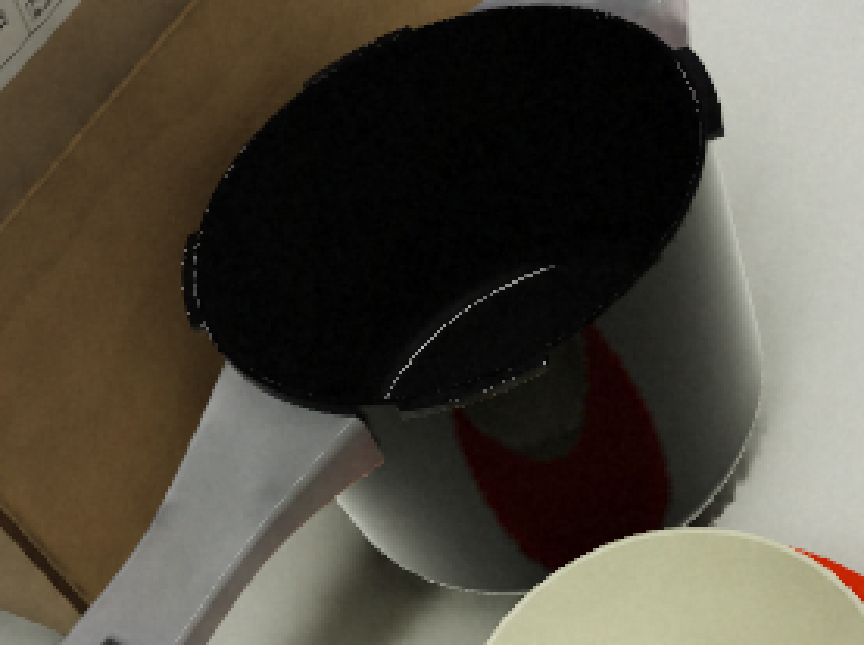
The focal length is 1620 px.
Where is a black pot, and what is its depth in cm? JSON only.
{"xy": [372, 291], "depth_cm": 41.2}
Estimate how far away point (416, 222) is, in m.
0.41
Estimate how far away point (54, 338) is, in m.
0.35
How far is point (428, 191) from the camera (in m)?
0.41
